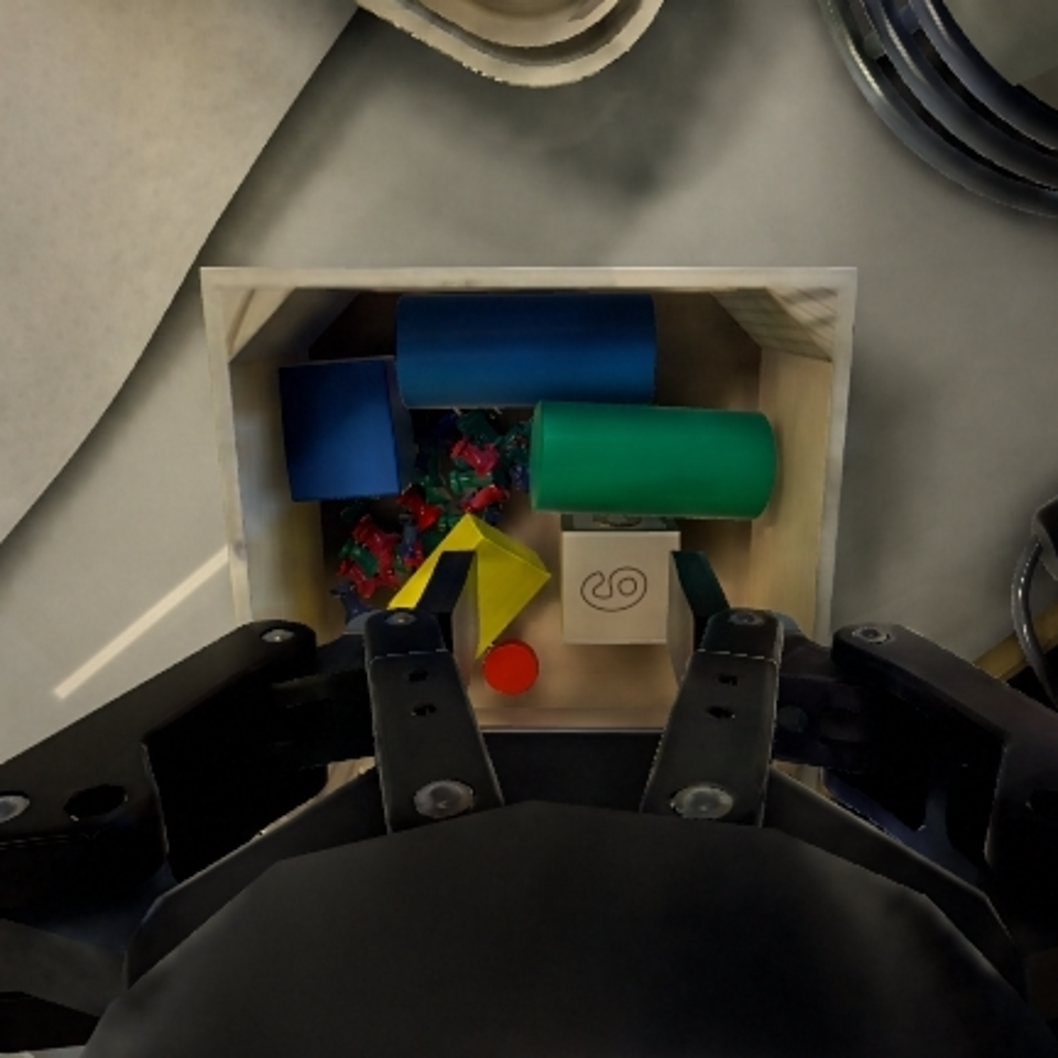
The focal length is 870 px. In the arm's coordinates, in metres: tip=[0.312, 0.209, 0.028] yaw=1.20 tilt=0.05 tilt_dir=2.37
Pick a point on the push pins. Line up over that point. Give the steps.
Push pins: pixel (481, 449)
Spot straight below the gripper: (567, 552)
Error right in the image ≈ -0.023 m
Error up in the image ≈ 0.022 m
Image right, in the arm's axes = (cos(yaw), sin(yaw)) = (cos(1.20), sin(1.20)) = (0.362, 0.932)
Image up, in the arm's axes = (-sin(yaw), cos(yaw)) = (-0.932, 0.362)
Move = error right * image right + error up * image up = -0.023 * (0.362, 0.932) + 0.022 * (-0.932, 0.362) = (-0.029, -0.013) m
Goal = tip + move = (0.312, 0.209) + (-0.029, -0.013) = (0.283, 0.196) m
Distance to move = sqrt((-0.029)^2 + (-0.013)^2) = 0.032 m
Lined up already (within 0.02 m)? 0.032 >= 0.02, so no
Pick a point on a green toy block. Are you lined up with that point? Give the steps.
Green toy block: pixel (706, 471)
Spot straight below the gripper: (567, 552)
Error right in the image ≈ 0.033 m
Error up in the image ≈ 0.021 m
Image right, in the arm's axes = (cos(yaw), sin(yaw)) = (cos(1.20), sin(1.20)) = (0.362, 0.932)
Image up, in the arm's axes = (-sin(yaw), cos(yaw)) = (-0.932, 0.362)
Move = error right * image right + error up * image up = 0.033 * (0.362, 0.932) + 0.021 * (-0.932, 0.362) = (-0.008, 0.038) m
Goal = tip + move = (0.312, 0.209) + (-0.008, 0.038) = (0.304, 0.247) m
Distance to move = sqrt((-0.008)^2 + 0.038^2) = 0.039 m
Lined up (within 0.02 m)? 0.039 >= 0.02, so no
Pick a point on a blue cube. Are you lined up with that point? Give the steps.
Blue cube: pixel (348, 397)
Spot straight below the gripper: (567, 552)
Error right in the image ≈ -0.052 m
Error up in the image ≈ 0.038 m
Image right, in the arm's axes = (cos(yaw), sin(yaw)) = (cos(1.20), sin(1.20)) = (0.362, 0.932)
Image up, in the arm's axes = (-sin(yaw), cos(yaw)) = (-0.932, 0.362)
Move = error right * image right + error up * image up = -0.052 * (0.362, 0.932) + 0.038 * (-0.932, 0.362) = (-0.054, -0.035) m
Goal = tip + move = (0.312, 0.209) + (-0.054, -0.035) = (0.258, 0.174) m
Distance to move = sqrt((-0.054)^2 + (-0.035)^2) = 0.064 m
Lined up (within 0.02 m)? 0.064 >= 0.02, so no
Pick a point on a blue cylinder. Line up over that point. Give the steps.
Blue cylinder: pixel (464, 371)
Spot straight below the gripper: (567, 552)
Error right in the image ≈ -0.025 m
Error up in the image ≈ 0.045 m
Image right, in the arm's axes = (cos(yaw), sin(yaw)) = (cos(1.20), sin(1.20)) = (0.362, 0.932)
Image up, in the arm's axes = (-sin(yaw), cos(yaw)) = (-0.932, 0.362)
Move = error right * image right + error up * image up = -0.025 * (0.362, 0.932) + 0.045 * (-0.932, 0.362) = (-0.051, -0.007) m
Goal = tip + move = (0.312, 0.209) + (-0.051, -0.007) = (0.261, 0.202) m
Distance to move = sqrt((-0.051)^2 + (-0.007)^2) = 0.051 m
Lined up already (within 0.02 m)? 0.051 >= 0.02, so no
